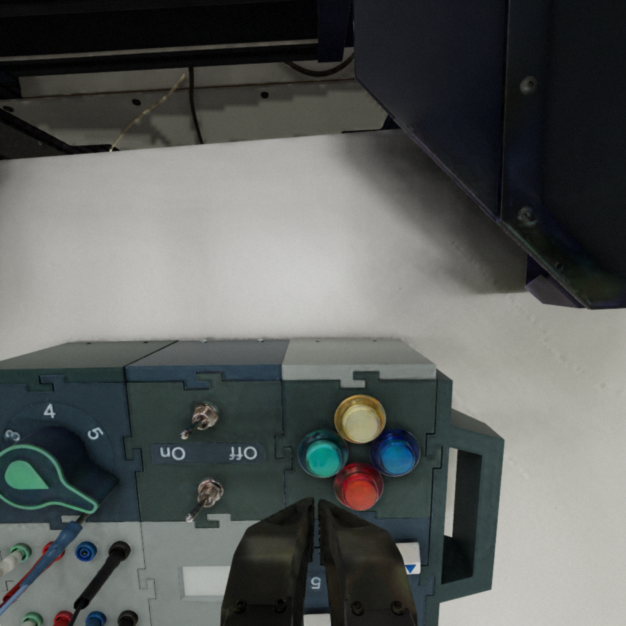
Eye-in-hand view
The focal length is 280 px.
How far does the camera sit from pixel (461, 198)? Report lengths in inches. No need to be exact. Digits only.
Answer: 10
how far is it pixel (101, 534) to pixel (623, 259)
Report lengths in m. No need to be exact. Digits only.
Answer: 0.35
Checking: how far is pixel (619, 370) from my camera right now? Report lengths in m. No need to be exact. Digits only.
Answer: 0.27
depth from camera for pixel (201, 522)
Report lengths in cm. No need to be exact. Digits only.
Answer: 20
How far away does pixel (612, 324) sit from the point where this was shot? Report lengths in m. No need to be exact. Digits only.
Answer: 0.26
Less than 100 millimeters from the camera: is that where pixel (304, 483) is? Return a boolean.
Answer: False
